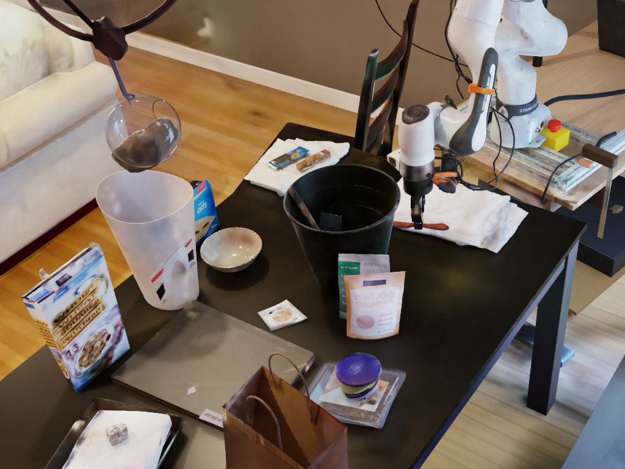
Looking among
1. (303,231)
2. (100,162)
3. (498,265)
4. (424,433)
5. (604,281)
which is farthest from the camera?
(100,162)

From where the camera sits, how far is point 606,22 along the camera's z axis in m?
2.828

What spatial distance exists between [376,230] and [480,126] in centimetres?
36.4

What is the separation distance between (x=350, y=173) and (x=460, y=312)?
1.446ft

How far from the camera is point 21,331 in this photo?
3.174m

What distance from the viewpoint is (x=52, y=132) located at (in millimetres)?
3361

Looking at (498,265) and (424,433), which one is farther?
(498,265)

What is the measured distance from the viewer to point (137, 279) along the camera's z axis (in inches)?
80.97

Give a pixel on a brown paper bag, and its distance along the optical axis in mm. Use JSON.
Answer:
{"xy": [257, 423], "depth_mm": 1623}

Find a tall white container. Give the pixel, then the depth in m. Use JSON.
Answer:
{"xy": [156, 247], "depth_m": 1.919}

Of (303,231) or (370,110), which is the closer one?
(303,231)

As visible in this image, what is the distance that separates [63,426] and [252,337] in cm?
47.4

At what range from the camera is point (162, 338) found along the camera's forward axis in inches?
77.99

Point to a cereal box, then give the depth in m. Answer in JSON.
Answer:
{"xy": [79, 326], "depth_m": 1.834}

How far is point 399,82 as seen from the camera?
2892mm

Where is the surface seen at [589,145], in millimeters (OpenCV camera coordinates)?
(794, -255, 2327)

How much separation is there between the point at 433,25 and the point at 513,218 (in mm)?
1650

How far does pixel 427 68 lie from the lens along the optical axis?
3.774 metres

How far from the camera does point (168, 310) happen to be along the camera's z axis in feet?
6.858

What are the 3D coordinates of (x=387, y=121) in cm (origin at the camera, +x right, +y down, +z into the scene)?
(28.1, -42.0, 302.2)
